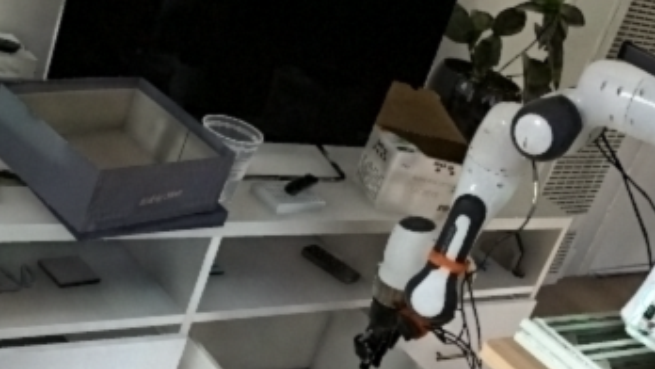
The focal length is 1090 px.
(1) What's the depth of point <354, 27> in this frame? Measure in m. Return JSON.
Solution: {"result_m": 2.31}
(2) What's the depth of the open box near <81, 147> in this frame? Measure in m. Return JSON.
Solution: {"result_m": 1.93}
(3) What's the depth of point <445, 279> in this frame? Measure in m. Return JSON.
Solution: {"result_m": 1.96}
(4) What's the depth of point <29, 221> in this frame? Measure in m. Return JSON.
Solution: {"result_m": 1.73}
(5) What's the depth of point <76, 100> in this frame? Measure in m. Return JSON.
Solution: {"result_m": 1.92}
